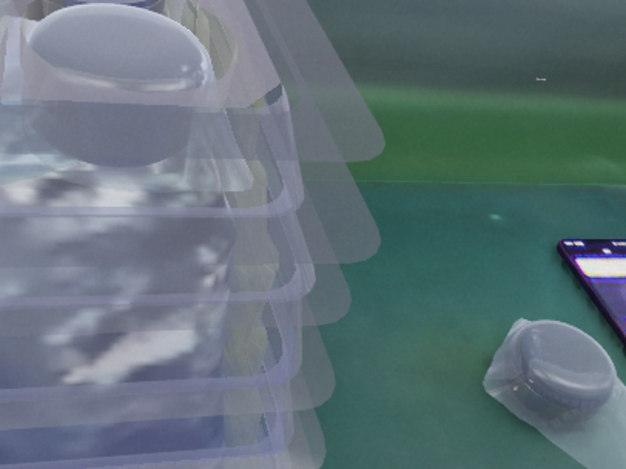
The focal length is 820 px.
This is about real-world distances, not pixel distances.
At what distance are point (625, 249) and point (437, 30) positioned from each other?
0.32 metres

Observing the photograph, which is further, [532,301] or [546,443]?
[532,301]

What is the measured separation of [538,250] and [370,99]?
192mm

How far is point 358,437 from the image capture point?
429mm

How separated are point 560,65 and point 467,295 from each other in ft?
1.28

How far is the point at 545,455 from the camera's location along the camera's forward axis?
0.45 m

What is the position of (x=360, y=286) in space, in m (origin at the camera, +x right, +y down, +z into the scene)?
(0.028, 0.031, 0.514)

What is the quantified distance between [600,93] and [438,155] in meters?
0.24

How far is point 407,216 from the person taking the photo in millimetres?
580

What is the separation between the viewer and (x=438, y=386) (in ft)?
1.54

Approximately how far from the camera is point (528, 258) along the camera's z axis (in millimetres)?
579

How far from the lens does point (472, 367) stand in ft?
1.60

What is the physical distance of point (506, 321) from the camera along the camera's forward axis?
524 mm

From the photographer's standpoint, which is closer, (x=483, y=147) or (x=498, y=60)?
(x=483, y=147)

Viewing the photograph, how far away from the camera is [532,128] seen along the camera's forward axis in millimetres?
719

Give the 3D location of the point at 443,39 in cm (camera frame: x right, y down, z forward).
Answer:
(12.8, -19.2, 81.3)

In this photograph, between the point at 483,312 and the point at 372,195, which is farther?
the point at 372,195

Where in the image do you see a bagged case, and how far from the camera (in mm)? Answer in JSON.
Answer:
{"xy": [575, 367], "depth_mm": 462}
